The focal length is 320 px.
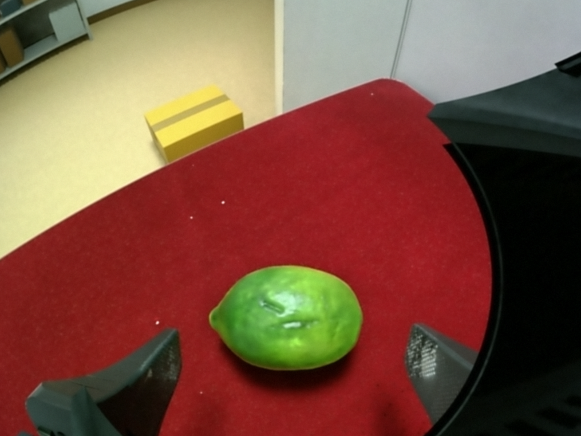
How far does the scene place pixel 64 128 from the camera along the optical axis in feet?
4.660

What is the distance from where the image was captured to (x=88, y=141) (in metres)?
1.355

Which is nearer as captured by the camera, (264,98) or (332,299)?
(332,299)

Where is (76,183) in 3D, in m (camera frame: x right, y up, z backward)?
(-0.962, 0.150, -1.208)

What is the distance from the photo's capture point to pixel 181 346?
0.193 metres

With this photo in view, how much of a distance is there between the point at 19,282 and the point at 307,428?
260mm

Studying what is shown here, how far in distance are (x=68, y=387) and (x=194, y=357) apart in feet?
0.445

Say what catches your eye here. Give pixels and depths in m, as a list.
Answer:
- green lime (283, 331): 0.146 m

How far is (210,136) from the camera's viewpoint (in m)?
1.176

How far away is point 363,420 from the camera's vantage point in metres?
0.171

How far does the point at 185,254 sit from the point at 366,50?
40.9cm

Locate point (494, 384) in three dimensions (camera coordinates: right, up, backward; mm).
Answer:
(11, -9, -13)

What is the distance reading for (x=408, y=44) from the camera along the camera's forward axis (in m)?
0.354

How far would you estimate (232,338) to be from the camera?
0.510 ft

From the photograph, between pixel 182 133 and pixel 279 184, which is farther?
pixel 182 133

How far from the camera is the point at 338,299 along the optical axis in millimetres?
159

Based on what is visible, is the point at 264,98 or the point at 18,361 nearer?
the point at 18,361

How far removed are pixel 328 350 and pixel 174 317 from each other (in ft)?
0.370
